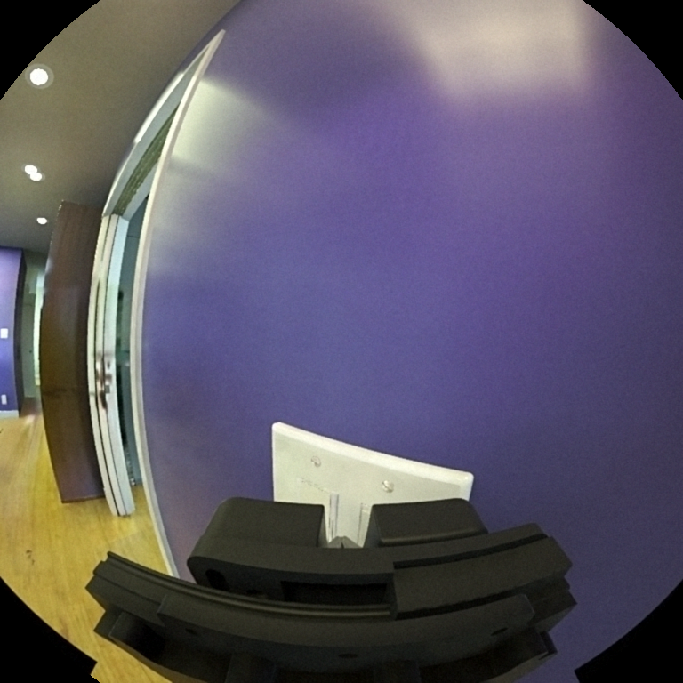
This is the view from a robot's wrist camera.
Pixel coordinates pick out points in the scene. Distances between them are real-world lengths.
Between pixel (291, 39) and pixel (461, 306), the distance is 14.7 in.
Seen from the camera, pixel (468, 342) lies at a depth of 4.5 in.
In camera coordinates, pixel (107, 398) has a depth of 54.4 in.
In this photo, of pixel (429, 148) and pixel (291, 39), the more distant one is pixel (291, 39).
Comparing pixel (486, 52) with pixel (191, 417), the nearer to the camera is pixel (486, 52).
Along the camera's viewing axis, pixel (461, 306) is 4.5 in out.
